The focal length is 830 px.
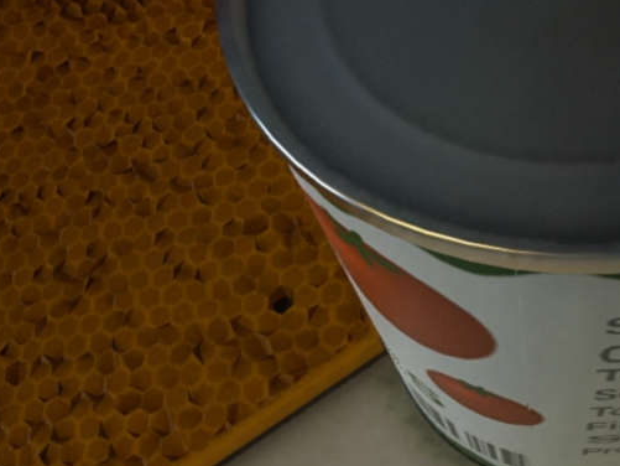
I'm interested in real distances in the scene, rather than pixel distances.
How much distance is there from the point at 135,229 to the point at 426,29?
137 millimetres

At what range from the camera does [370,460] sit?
0.566 ft

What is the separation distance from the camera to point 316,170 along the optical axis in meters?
0.07

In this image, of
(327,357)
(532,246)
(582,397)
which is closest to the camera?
(532,246)

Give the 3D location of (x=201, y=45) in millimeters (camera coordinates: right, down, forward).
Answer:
(-30, -52, 233)

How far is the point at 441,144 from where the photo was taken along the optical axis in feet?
0.25

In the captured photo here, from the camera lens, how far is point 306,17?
0.09 meters

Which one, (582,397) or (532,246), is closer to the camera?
(532,246)

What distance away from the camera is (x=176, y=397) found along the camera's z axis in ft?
0.59

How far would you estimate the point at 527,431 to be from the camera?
0.401 ft

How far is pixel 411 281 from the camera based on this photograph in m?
0.09

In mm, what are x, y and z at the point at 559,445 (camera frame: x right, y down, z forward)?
(38, 32, 126)

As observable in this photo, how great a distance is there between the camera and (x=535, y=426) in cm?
11.8

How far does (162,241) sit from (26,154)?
5.5cm

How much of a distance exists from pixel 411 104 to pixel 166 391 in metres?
0.12

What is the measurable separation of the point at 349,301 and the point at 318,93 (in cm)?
10.4

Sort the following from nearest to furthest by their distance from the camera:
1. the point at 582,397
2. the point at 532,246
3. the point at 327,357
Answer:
1. the point at 532,246
2. the point at 582,397
3. the point at 327,357

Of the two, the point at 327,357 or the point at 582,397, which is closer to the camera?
the point at 582,397

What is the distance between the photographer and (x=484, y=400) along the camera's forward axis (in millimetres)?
115

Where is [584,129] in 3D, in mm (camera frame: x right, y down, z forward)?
(24, -9, 74)

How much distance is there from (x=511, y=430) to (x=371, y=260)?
0.05 metres

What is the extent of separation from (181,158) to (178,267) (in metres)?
0.03
